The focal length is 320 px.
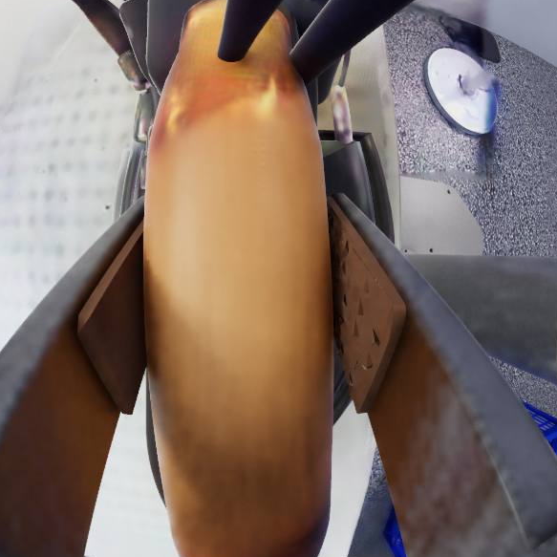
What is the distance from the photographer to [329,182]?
145mm

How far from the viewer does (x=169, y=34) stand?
0.207 feet

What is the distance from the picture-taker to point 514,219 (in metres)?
1.26

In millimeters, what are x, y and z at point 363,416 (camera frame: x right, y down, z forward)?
(72, 116, 250)

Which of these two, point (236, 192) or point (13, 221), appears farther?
point (13, 221)

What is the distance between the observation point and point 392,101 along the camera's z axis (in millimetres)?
231

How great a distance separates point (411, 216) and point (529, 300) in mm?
555

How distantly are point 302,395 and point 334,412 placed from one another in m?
0.14

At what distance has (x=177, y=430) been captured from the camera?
0.05 metres

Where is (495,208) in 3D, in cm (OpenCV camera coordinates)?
(101.0, -30.1, 124.3)

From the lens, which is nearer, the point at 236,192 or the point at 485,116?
the point at 236,192

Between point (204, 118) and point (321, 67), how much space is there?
2.8 cm

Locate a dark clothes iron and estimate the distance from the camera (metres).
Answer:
(229, 115), 0.051 metres

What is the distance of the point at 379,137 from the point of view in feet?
0.76

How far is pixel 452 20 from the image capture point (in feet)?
3.71

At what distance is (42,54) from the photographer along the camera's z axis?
19.2 centimetres

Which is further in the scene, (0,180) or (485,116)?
(485,116)

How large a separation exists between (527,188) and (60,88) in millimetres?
1825
